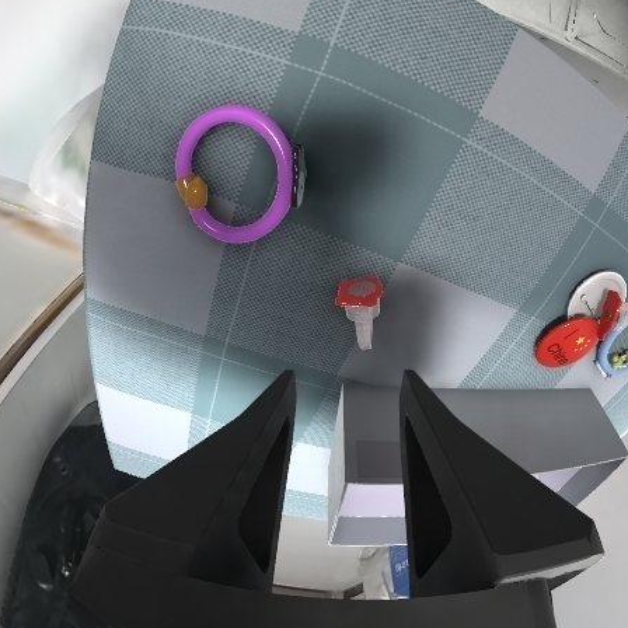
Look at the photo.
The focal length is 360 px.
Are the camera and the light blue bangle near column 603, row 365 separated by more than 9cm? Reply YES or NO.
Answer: YES
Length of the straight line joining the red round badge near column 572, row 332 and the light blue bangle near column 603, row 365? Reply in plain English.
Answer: roughly 5.6cm
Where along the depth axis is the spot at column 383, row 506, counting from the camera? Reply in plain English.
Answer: Its depth is about 23.1cm.
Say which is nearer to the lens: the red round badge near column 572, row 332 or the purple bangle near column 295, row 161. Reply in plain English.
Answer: The purple bangle, I think.
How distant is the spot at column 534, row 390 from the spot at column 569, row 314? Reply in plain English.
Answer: Best guess: 6.4cm.
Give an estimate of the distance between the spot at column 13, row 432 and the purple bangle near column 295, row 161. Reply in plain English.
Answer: Best guess: 42.1cm.
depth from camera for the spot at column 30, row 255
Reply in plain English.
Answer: Its depth is about 43.1cm.
